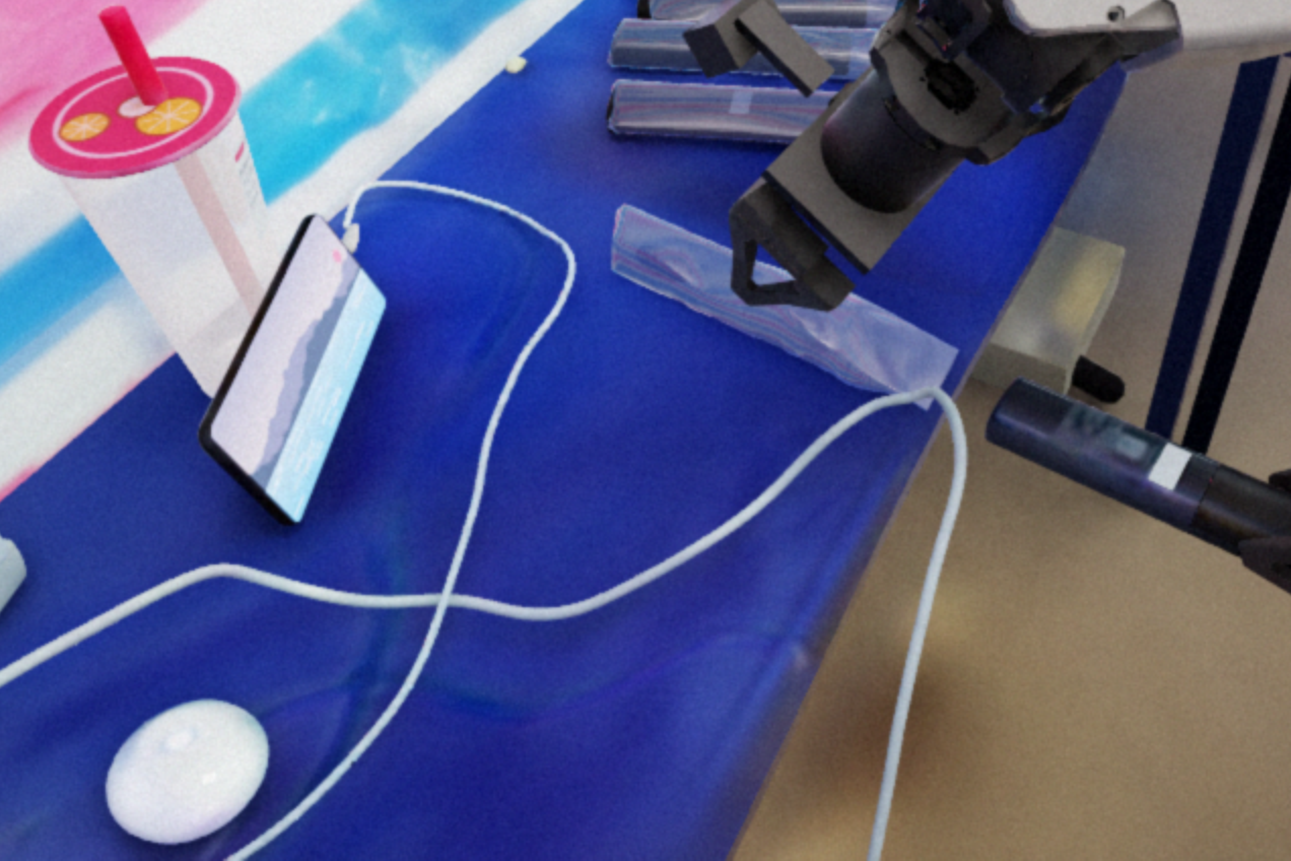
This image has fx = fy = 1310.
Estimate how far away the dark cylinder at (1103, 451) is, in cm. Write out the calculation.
True size ≈ 10.7 cm
Endpoints: (996, 402), (1203, 497)
Size in the image = √((1203 - 996)² + (497 - 402)²) = 228 px
Distance from the camera = focal length · true size / size in the image = 1310 · 10.7 / 228 = 61.5 cm
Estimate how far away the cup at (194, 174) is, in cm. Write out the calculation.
True size ≈ 8.1 cm
Endpoints: (103, 242), (245, 138)
Size in the image = √((245 - 103)² + (242 - 138)²) = 176 px
Distance from the camera = focal length · true size / size in the image = 1310 · 8.1 / 176 = 60.3 cm
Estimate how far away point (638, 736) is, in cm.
55.8
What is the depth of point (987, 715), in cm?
136.5
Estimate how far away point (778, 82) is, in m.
0.907
